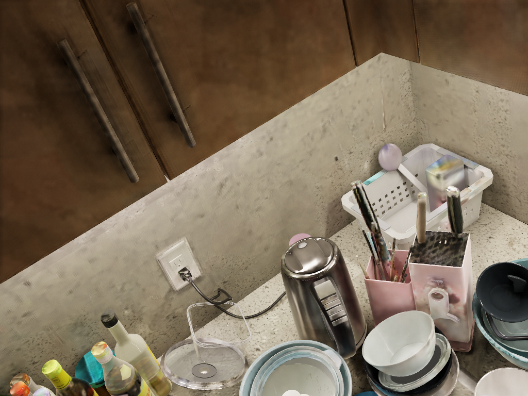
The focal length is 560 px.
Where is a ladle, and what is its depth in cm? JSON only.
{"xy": [392, 157], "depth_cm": 142.2}
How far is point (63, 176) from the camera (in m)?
0.733
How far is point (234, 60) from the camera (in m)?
0.802
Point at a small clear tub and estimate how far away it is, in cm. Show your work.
Pixel: (221, 331)
Edges: (191, 334), (248, 328)
Size in pixels = sqrt((248 - 191)^2 + (334 - 328)^2) = 57 px
Physical size ≈ 13.0 cm
Depth = focal length * physical size / size in pixels = 560 * 13.0 / 57 = 127.7 cm
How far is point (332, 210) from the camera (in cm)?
147.0
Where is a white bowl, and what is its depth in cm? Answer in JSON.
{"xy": [416, 341], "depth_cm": 111.2}
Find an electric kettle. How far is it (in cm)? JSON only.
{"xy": [336, 316], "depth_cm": 105.3}
